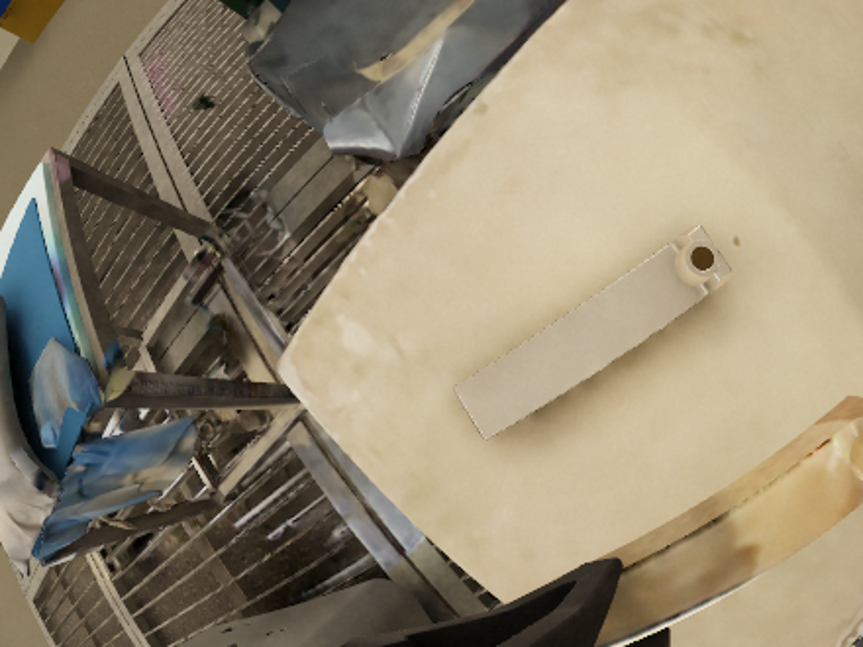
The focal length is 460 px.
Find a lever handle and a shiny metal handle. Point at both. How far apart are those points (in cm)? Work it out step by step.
Lever handle: at (628, 324), depth ~ 17.8 cm
Shiny metal handle: at (777, 508), depth ~ 10.0 cm
Gap in the image plane ~ 5.5 cm
Depth gap = 17.8 - 10.0 = 7.8 cm
Total distance = sqrt(gap in the image plane**2 + depth gap**2) = sqrt(5.5**2 + 7.8**2) = 9.5 cm
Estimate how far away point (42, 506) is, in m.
0.265
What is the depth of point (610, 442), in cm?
19.3
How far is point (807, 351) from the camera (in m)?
0.171
